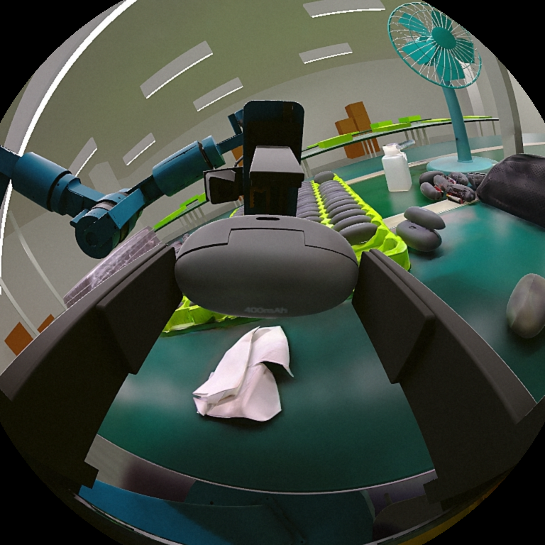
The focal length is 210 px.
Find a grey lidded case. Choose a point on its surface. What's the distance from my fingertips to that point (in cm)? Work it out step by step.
Where the fingertips would meet: pixel (266, 276), depth ≈ 7.7 cm
Grey lidded case: pixel (248, 286), depth ≈ 6.2 cm
Ahead = object depth - fingertip depth = 6.2 - 7.7 = -1.5 cm
Right of the fingertips ≈ -0.5 cm
Down from the fingertips ≈ 0.3 cm
Total distance = sqrt(ahead^2 + right^2 + down^2) = sqrt((-1.5)^2 + (-0.5)^2 + 0.3^2) = 1.6 cm
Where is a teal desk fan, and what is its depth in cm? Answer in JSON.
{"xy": [475, 164], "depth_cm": 30.8}
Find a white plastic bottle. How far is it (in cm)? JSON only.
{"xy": [397, 167], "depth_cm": 36.2}
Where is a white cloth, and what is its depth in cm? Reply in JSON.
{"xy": [236, 372], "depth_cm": 17.5}
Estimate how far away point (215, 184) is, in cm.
15.2
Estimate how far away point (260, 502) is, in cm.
32.6
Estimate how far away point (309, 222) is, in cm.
8.0
